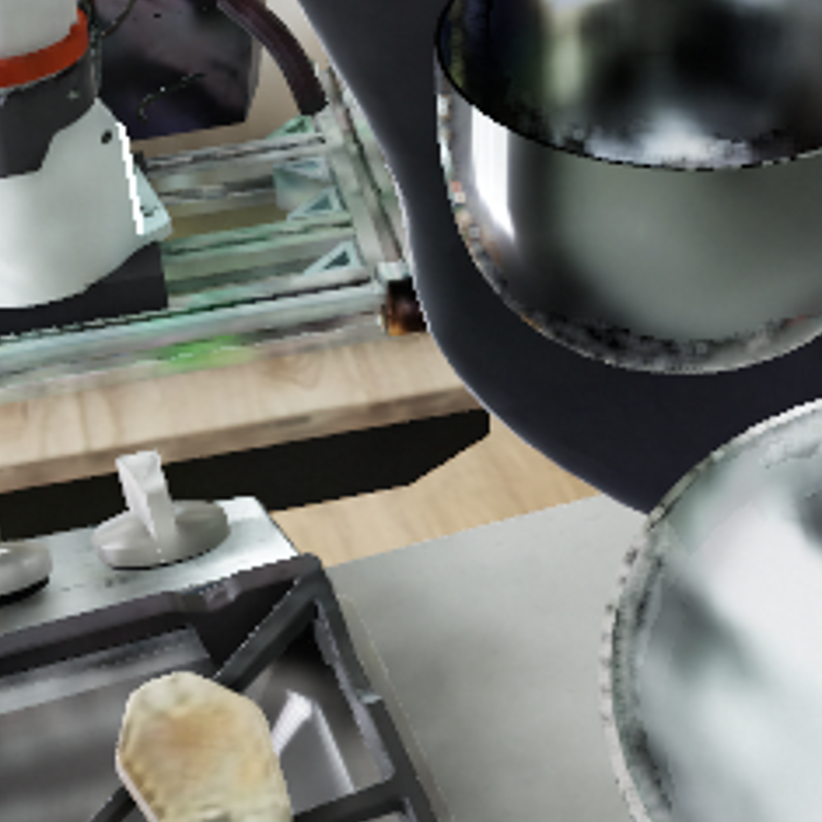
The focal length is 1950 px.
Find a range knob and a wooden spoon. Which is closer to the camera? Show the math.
Range knob: pixel (138, 540), depth: about 78.3 cm
Wooden spoon: pixel (232, 774), depth: about 64.1 cm
Comparison: 64.1 < 78.3
Answer: wooden spoon
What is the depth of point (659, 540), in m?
0.172
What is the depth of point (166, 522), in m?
0.780
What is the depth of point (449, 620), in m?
0.782
